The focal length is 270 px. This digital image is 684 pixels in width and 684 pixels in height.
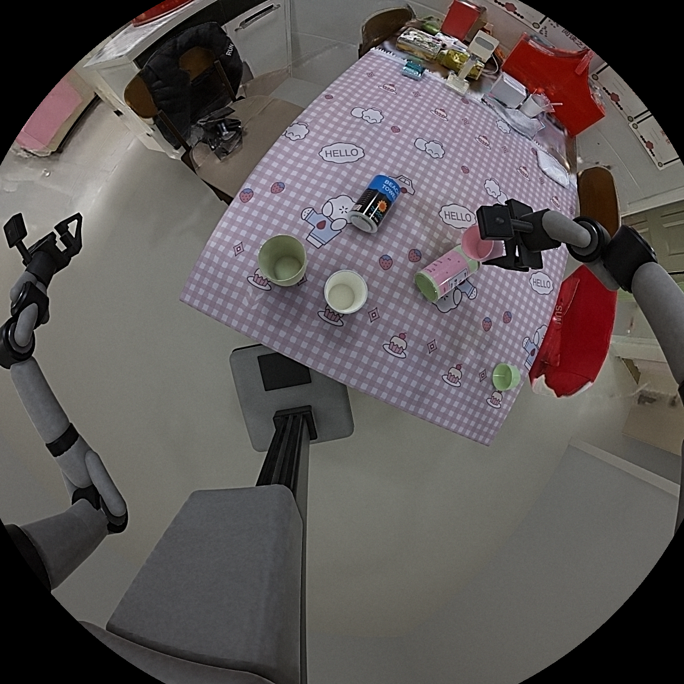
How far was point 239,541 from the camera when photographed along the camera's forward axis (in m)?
0.21

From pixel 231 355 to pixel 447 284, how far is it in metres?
0.90

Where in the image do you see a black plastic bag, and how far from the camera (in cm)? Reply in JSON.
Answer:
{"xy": [219, 138], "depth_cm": 67.2}

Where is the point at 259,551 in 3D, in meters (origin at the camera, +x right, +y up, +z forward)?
(-0.081, -0.207, 0.196)

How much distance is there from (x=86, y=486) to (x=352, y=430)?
1.01m

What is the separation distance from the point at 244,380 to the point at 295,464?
543 millimetres

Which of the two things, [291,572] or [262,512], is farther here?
[262,512]

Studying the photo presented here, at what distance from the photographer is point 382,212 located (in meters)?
0.47

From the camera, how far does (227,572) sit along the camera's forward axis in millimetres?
164

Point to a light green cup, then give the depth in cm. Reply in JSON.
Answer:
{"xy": [504, 375], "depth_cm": 57.4}

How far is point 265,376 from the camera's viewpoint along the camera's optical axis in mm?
1049

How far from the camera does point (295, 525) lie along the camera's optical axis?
11.21 inches

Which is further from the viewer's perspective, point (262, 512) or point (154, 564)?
point (262, 512)

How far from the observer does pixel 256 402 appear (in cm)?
105.8

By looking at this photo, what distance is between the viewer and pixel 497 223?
262 millimetres

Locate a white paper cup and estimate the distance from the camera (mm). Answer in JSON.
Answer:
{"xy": [345, 292], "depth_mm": 521}

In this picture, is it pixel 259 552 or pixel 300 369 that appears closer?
pixel 259 552

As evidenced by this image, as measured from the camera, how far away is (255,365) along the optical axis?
3.440ft

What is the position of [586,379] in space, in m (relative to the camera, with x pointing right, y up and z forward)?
(0.740, -0.112, 0.555)

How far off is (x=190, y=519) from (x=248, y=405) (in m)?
0.84
